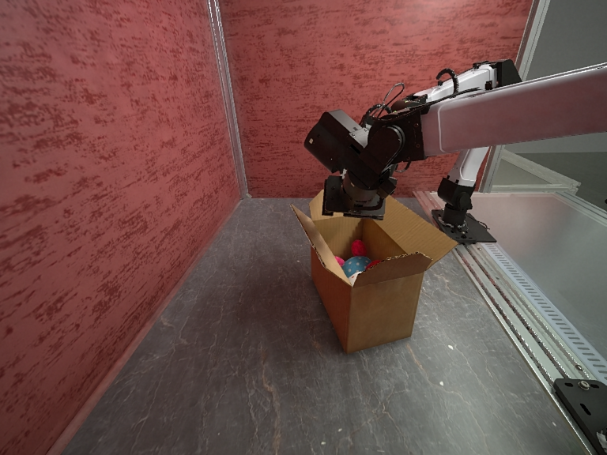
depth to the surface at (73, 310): 43.0 cm
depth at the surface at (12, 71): 34.0 cm
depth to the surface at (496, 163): 103.2 cm
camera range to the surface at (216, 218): 95.6 cm
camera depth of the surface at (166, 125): 65.1 cm
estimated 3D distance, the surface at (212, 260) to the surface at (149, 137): 35.0 cm
